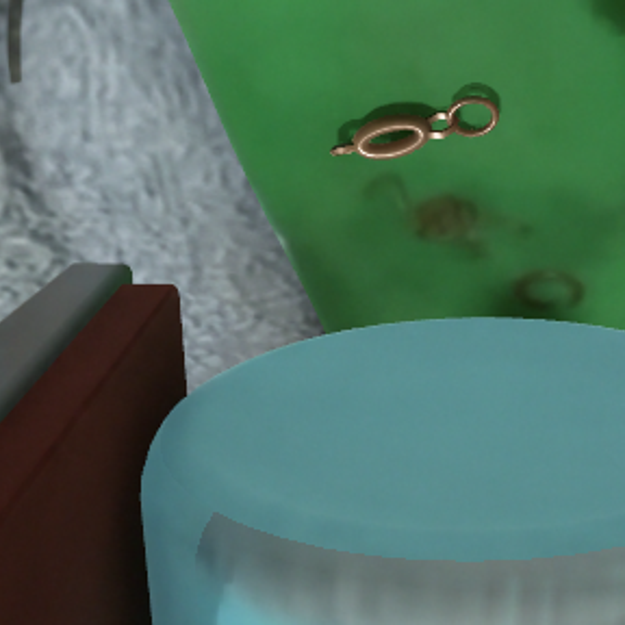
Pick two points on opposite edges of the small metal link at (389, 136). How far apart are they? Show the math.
Actual span ≈ 1.6 cm
Edge pixels: (330, 151), (498, 110)
Apparent span = √((498 - 330)² + (151 - 110)²) = 173 px
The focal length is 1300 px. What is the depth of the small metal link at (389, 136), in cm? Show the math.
Distance from the camera = focal length × actual span / apparent span = 1300 × 1.6 / 173 = 12.0 cm
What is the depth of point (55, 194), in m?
0.128
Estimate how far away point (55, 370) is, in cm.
6.0
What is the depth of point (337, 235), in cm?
12.6
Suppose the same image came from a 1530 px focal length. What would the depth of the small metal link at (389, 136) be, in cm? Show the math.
Distance from the camera = focal length × actual span / apparent span = 1530 × 1.6 / 173 = 14.2 cm
